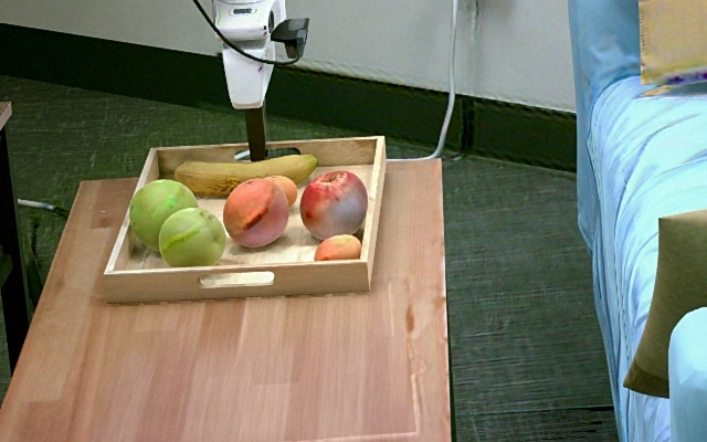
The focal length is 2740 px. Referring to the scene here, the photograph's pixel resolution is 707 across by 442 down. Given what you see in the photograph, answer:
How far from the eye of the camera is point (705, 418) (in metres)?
2.156

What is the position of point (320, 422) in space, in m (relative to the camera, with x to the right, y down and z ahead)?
(-0.032, 0.196, 2.661)

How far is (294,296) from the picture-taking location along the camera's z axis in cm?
299.0

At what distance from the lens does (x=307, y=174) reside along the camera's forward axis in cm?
330.7

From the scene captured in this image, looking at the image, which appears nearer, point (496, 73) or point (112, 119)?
point (496, 73)

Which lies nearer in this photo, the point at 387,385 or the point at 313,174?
the point at 387,385

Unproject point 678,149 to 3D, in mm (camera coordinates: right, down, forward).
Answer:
(405, -89, 3414)

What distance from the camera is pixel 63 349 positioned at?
2.892 metres

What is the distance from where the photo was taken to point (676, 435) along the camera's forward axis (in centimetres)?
220.0

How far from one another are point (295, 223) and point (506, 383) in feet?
2.784

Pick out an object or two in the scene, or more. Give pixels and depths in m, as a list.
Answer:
- large reddish-orange fruit (253,204): 3.093 m
- red apple (327,209): 3.091 m

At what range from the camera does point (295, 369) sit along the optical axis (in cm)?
279.3

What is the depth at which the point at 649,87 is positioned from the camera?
12.052ft

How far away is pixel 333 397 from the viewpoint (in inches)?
107.03

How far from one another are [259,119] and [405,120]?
1723mm

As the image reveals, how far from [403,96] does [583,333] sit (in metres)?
1.019

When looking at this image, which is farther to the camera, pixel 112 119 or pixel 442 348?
pixel 112 119

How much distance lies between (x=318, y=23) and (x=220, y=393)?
2.418 meters
